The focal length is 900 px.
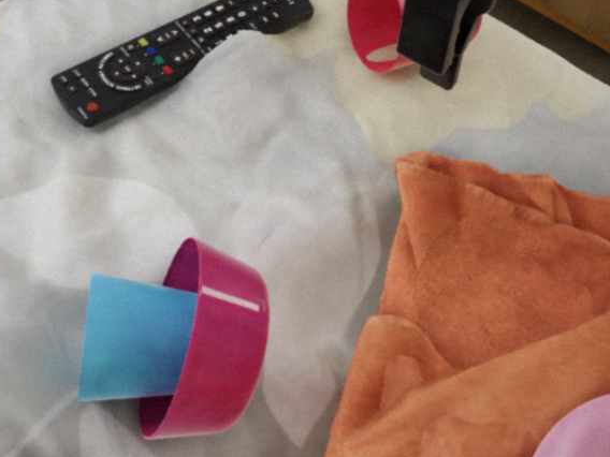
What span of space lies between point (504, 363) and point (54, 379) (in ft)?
0.883

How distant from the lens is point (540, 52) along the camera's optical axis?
74.4cm

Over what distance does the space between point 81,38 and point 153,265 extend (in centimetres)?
20.1

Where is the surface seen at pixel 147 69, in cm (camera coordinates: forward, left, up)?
(66.0, 11.5, 11.7)

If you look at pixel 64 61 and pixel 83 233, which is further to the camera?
pixel 64 61

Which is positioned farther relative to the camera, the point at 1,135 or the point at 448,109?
the point at 448,109

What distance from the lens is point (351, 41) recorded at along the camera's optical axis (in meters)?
0.705

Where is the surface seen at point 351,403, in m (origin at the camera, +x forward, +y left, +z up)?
(0.518, -0.027, -0.100)

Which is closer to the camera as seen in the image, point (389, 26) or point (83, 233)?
point (83, 233)

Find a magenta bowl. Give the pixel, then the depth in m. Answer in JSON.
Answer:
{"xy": [237, 339], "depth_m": 0.490}

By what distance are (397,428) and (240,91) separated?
291mm

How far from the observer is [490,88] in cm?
70.5

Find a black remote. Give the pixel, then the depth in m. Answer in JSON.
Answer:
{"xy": [280, 5], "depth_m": 0.707}

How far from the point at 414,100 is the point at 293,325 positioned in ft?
0.650

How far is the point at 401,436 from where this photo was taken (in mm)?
485

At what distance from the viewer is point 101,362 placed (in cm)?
50.9

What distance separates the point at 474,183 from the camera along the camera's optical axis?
0.631m

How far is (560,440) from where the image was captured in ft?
1.367

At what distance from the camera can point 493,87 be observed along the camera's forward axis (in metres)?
0.706
